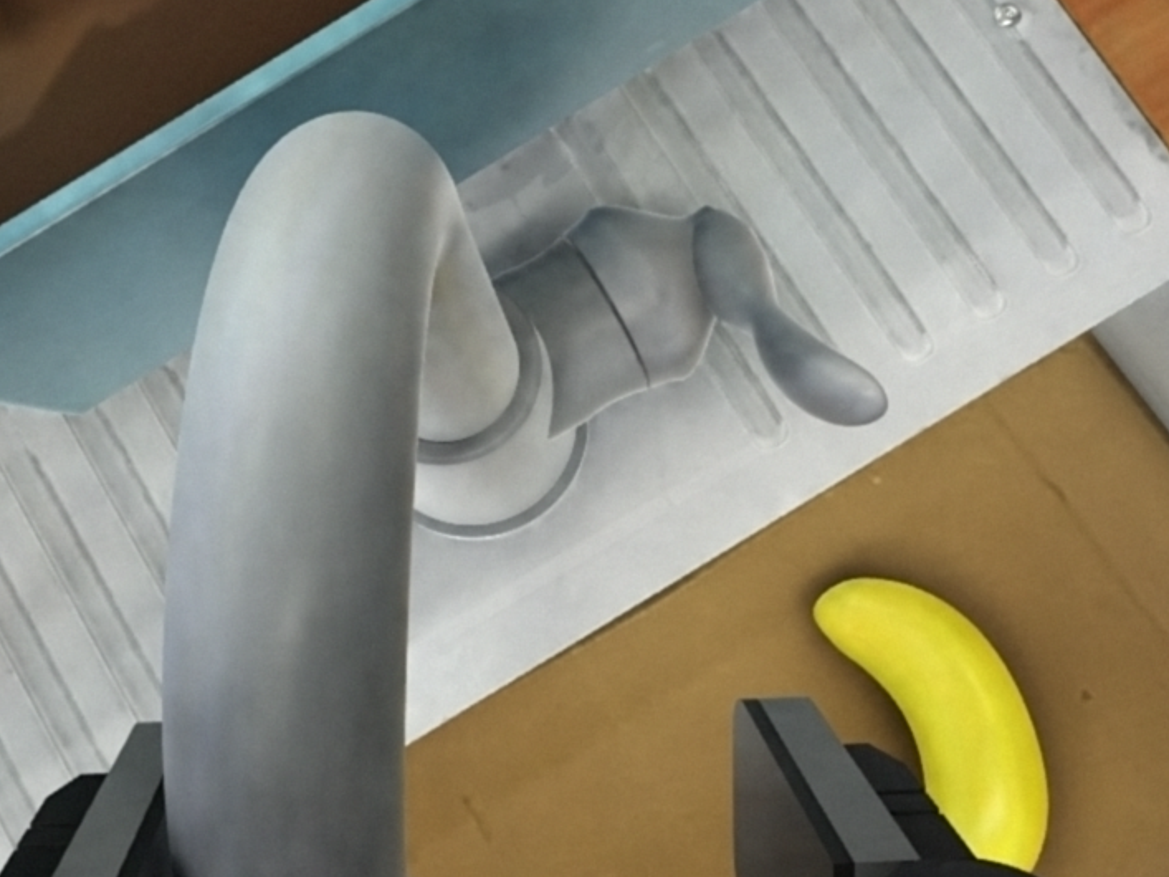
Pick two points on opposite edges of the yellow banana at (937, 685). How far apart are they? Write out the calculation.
Actual size ≈ 7.6 cm
Opposite edges: (869, 579), (1041, 847)
Apparent size = √((1041 - 869)² + (847 - 579)²) = 318 px
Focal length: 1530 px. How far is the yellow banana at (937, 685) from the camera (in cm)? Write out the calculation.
Distance from the camera = focal length · actual size / apparent size = 1530 · 7.6 / 318 = 36.6 cm
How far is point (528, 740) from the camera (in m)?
0.425
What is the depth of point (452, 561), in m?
0.333
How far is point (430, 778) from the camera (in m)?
0.428
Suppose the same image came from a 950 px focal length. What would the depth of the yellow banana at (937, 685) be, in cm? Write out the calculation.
Distance from the camera = focal length · actual size / apparent size = 950 · 7.6 / 318 = 22.7 cm
